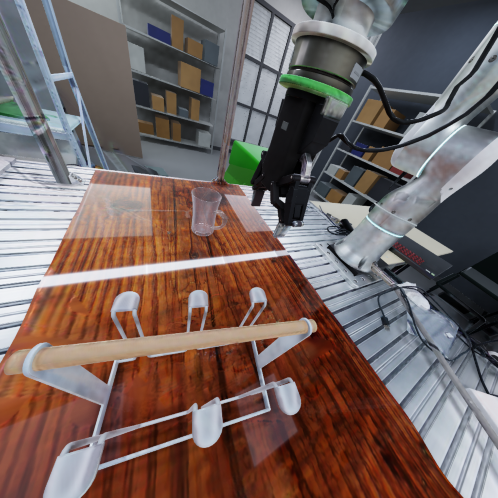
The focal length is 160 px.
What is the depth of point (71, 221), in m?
0.425
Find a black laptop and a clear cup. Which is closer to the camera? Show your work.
Black laptop: at (421, 264), depth ≈ 86.8 cm
Clear cup: at (201, 203), depth ≈ 43.8 cm
Comparison: 43.8 < 86.8
Closer: clear cup
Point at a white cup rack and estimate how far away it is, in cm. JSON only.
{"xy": [51, 365], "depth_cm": 11.1}
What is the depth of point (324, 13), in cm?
15.0
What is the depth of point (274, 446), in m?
0.241
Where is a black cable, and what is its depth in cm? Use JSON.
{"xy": [462, 354], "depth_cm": 46.3}
